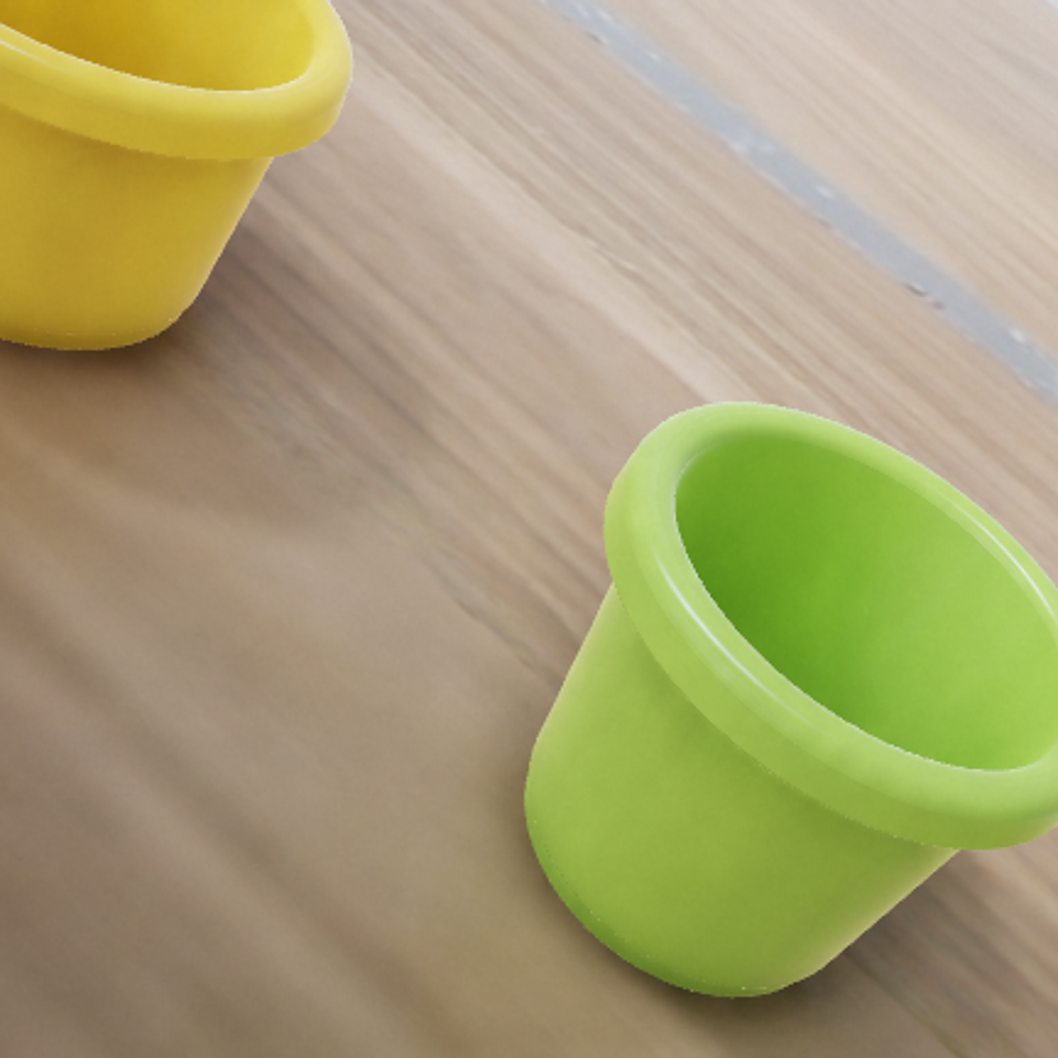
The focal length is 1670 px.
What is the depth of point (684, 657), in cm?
12.7
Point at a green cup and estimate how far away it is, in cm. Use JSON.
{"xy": [716, 755], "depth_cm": 13.3}
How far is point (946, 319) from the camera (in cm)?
29.4
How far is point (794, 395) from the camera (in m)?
0.245
